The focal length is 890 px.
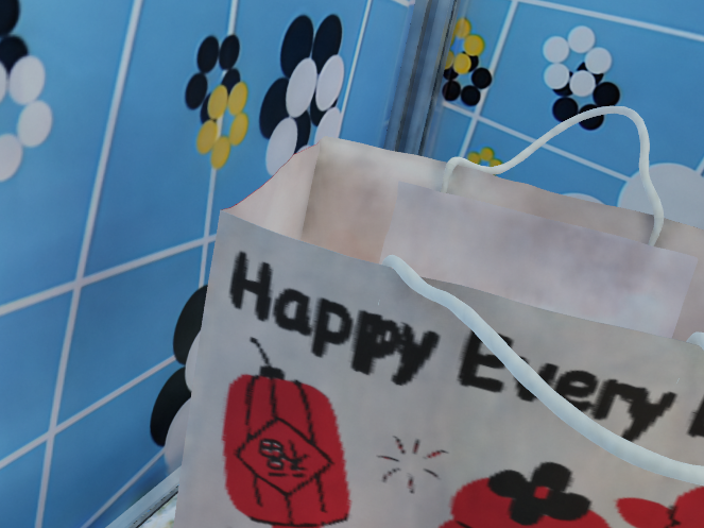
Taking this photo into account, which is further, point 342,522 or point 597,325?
point 342,522

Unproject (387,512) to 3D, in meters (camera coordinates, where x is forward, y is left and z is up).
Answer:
(0.303, -0.012, -0.084)

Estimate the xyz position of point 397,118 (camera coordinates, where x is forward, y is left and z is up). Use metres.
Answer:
(0.768, -0.039, 0.125)

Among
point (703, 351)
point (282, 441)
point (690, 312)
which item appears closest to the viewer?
point (703, 351)

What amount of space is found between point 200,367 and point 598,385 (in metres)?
0.131

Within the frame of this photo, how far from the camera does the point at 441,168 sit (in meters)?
0.386

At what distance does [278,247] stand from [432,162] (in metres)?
0.131

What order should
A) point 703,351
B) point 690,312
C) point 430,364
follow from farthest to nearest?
point 690,312, point 430,364, point 703,351

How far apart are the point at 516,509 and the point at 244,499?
0.097 metres

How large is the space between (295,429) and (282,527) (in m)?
0.043

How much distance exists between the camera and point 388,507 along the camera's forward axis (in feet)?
0.992

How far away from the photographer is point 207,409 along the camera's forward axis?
0.311 m

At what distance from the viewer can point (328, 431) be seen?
298 mm

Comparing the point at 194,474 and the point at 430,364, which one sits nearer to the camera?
the point at 430,364

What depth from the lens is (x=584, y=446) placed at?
276mm

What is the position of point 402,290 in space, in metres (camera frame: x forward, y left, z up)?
(0.267, -0.015, -0.008)

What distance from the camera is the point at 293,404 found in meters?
0.298

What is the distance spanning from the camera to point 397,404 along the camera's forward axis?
11.23 inches

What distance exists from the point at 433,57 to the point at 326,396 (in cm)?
50.2

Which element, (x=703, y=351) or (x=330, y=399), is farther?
(x=330, y=399)

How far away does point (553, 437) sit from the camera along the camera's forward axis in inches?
10.88

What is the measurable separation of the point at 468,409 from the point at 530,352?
29mm

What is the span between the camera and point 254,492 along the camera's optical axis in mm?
319
